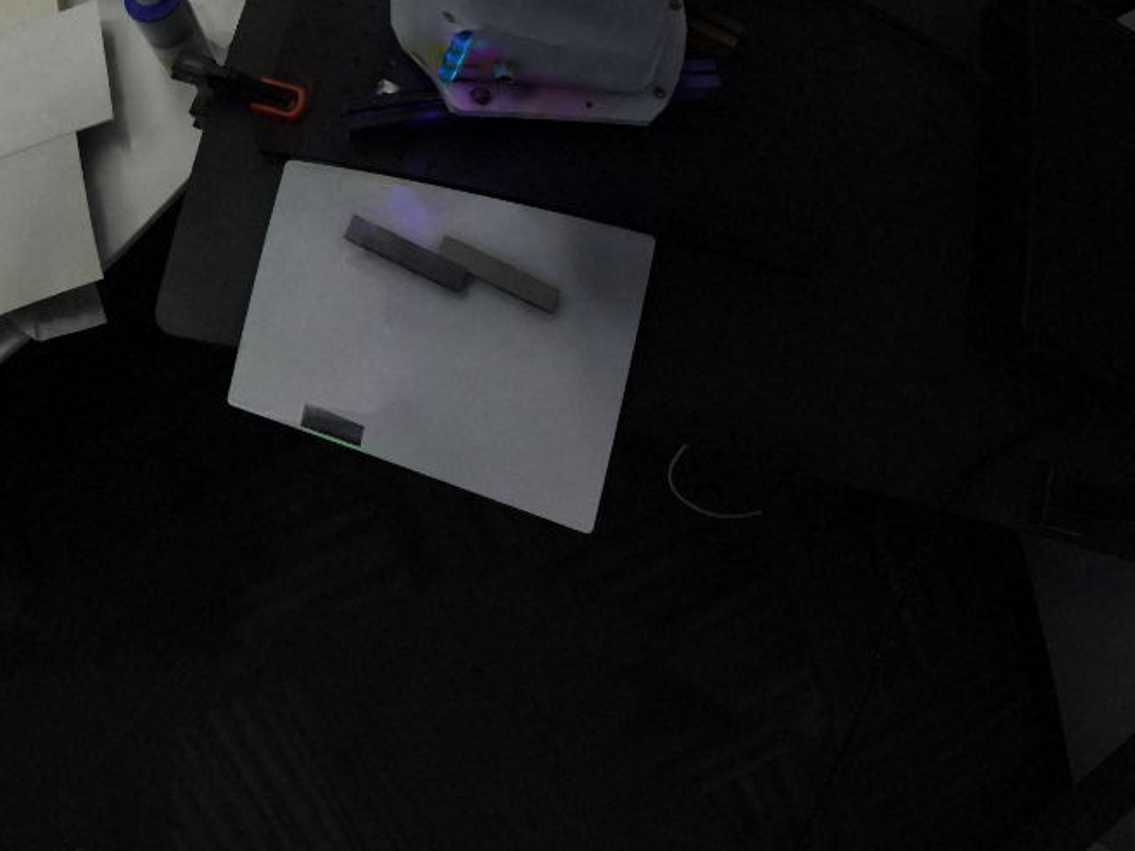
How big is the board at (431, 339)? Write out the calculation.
Actual span ≈ 28.7 cm
Endpoints: (250, 297), (625, 385)
Span in pixels = √((625 - 250)² + (385 - 297)²) = 385 px
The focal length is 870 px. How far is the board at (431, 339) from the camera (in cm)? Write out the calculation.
Depth = focal length · actual span / span in pixels = 870 · 28.7 / 385 = 64.9 cm
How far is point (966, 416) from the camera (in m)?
0.680
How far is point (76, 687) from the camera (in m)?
1.482
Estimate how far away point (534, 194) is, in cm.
62.4
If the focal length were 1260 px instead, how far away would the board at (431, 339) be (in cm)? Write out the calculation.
Depth = focal length · actual span / span in pixels = 1260 · 28.7 / 385 = 93.9 cm
